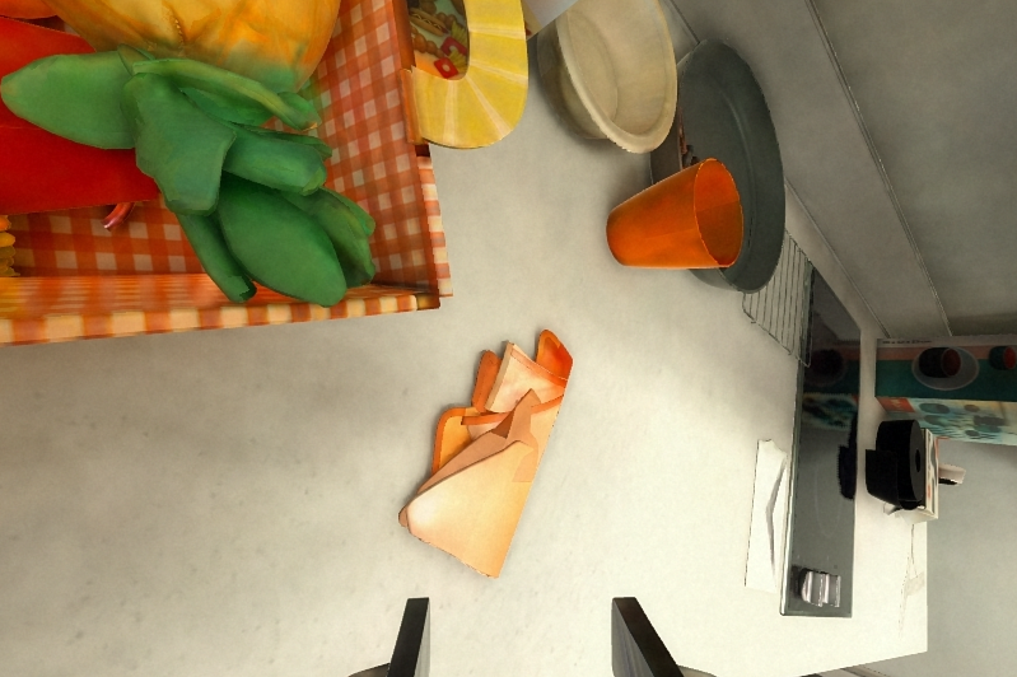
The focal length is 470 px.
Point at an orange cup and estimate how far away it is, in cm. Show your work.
Location: (682, 230)
Opposite edges: (655, 183), (698, 268)
Size in the image = √((698 − 655)² + (268 − 183)²) = 95 px
Physical size ≈ 7.0 cm
Distance = focal length × physical size / size in the image = 470 × 7.0 / 95 = 34.6 cm
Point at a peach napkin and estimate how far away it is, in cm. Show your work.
Location: (471, 467)
Opposite edges: (446, 552), (520, 347)
Size in the image = √((520 − 446)² + (552 − 347)²) = 218 px
Physical size ≈ 13.0 cm
Distance = focal length × physical size / size in the image = 470 × 13.0 / 218 = 28.0 cm
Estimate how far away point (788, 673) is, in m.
0.582
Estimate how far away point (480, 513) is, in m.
0.271
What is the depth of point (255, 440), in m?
0.210
